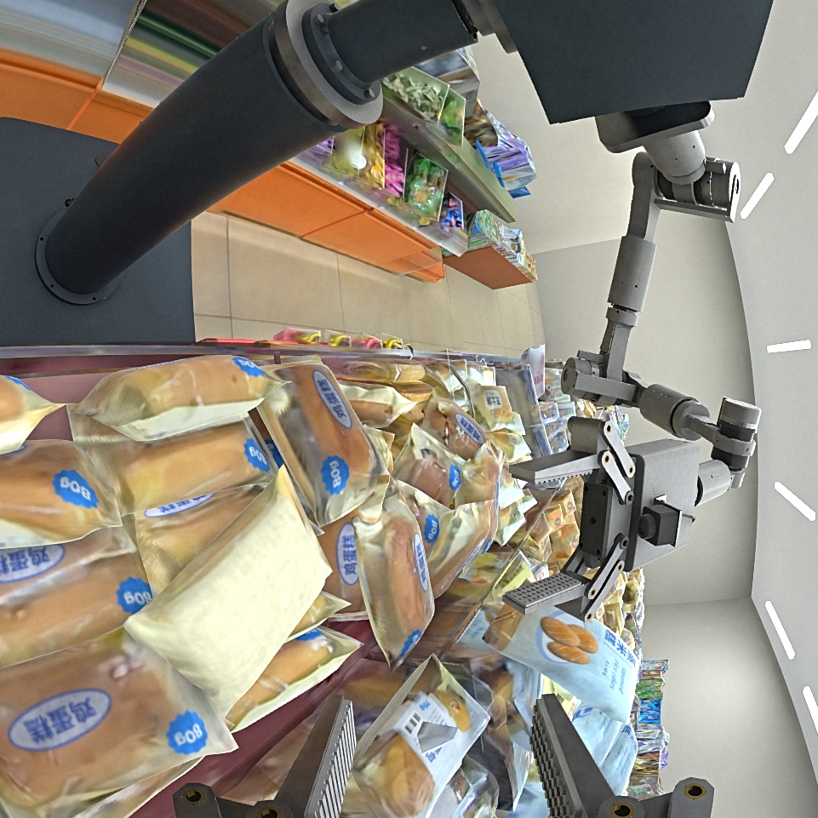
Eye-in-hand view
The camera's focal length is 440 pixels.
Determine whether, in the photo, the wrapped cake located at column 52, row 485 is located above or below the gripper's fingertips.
above
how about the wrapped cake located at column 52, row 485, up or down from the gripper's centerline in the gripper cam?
up
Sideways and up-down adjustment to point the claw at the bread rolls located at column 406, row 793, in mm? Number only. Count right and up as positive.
-22, -149
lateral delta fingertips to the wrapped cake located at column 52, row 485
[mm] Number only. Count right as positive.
-200
